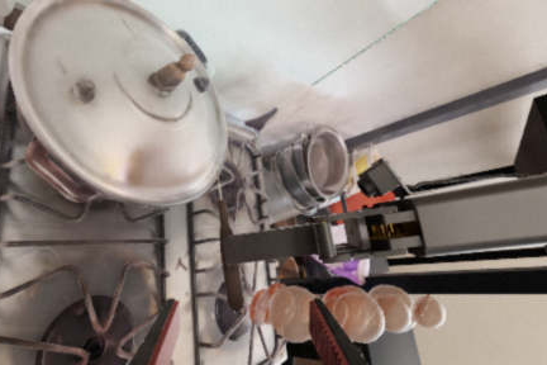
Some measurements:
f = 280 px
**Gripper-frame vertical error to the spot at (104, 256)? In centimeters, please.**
Down 3.0 centimeters.

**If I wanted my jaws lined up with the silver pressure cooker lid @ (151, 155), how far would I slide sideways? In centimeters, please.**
Left 9.1 centimeters.

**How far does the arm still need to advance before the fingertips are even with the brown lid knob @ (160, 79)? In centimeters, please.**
10.2 centimeters.

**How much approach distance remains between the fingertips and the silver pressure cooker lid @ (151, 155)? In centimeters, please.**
10.0 centimeters.

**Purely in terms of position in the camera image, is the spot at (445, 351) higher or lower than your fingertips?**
Lower.

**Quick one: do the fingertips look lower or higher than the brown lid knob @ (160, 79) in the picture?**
Lower.

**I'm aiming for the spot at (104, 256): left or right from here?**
Left.

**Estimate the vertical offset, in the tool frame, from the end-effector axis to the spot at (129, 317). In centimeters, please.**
Down 11.1 centimeters.

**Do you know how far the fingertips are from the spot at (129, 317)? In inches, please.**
9.8 inches.

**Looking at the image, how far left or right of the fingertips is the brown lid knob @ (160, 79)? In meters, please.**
Left 0.080 meters.

